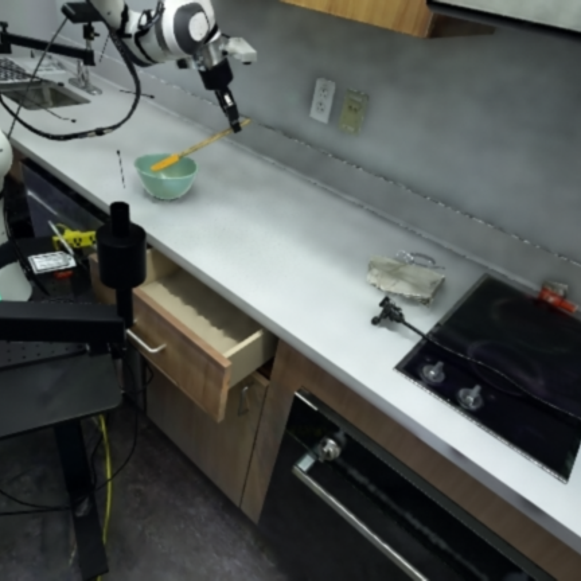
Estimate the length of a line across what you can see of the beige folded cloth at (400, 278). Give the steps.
True size ≈ 16.8 cm
Endpoints: (368, 267), (436, 291)
Size in the image = √((436 − 368)² + (291 − 267)²) = 72 px
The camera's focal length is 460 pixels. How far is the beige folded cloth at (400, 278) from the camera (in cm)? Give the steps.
Depth = focal length × true size / size in the image = 460 × 16.8 / 72 = 107.3 cm
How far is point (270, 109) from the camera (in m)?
1.499
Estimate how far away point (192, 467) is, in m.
1.588
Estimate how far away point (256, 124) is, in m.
1.542
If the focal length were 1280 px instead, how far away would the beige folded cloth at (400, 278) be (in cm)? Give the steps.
Depth = focal length × true size / size in the image = 1280 × 16.8 / 72 = 298.7 cm
